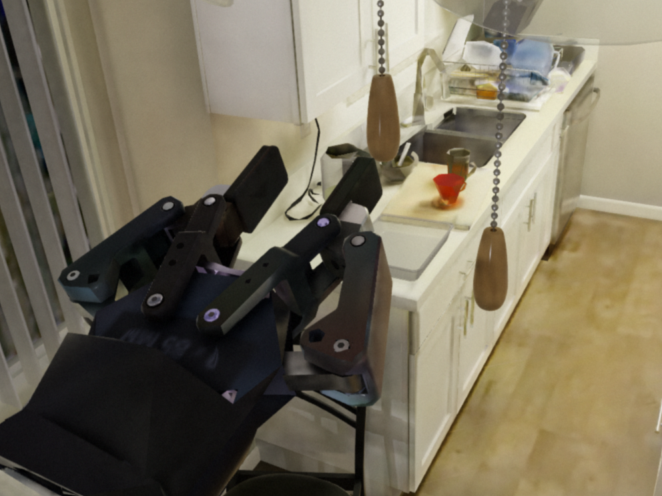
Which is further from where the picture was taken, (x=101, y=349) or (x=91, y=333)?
(x=91, y=333)

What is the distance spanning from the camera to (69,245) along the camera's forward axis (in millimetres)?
1787

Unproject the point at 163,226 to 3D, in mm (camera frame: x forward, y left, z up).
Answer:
(302, 70, 9)

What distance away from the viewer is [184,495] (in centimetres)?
21.4

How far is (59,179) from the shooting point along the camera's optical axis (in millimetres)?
1691

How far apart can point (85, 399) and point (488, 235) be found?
0.624ft

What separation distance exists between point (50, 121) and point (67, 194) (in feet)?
0.596

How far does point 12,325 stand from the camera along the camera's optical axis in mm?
1676

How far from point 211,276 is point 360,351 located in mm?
75

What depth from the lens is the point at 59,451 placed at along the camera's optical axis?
201 millimetres

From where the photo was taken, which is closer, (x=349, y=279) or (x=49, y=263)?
(x=349, y=279)

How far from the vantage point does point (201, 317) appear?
0.814 ft

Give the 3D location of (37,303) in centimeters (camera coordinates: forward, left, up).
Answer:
(171.5, 69.3, -13.2)

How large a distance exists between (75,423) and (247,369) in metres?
0.055

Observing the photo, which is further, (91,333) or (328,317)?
(91,333)

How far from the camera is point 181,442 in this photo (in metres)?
0.213

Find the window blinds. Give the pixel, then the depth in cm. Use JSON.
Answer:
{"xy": [16, 8], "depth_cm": 149.7}

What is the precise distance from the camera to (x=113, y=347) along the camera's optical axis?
0.744ft
